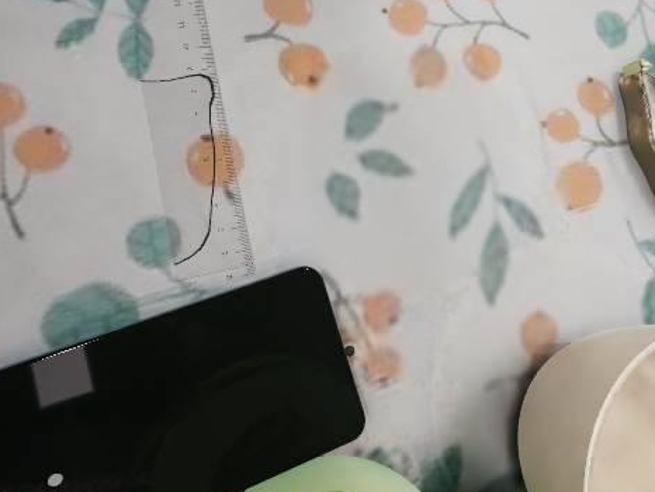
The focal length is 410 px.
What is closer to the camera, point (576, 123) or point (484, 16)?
point (484, 16)

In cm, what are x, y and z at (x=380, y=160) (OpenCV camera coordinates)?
(2.2, -4.1, 19.5)

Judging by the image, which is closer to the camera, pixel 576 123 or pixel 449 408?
pixel 449 408

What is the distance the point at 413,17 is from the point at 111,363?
0.206m

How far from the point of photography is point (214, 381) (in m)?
0.164

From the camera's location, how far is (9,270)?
0.462 ft

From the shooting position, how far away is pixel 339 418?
0.183m

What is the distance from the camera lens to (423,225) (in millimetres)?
204

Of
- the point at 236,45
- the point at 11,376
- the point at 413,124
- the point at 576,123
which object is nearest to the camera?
the point at 11,376

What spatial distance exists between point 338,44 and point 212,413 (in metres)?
0.168

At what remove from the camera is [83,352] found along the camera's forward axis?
0.478ft

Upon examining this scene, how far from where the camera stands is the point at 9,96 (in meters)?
0.137

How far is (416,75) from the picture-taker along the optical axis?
201 millimetres

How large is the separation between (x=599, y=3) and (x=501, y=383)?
0.210 m

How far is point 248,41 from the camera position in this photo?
170 millimetres

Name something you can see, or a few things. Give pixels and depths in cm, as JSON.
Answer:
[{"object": "black smartphone", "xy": [281, 397], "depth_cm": 17.4}]

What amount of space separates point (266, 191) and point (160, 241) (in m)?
0.049

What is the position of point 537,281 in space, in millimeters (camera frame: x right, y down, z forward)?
(98, 14, 227)
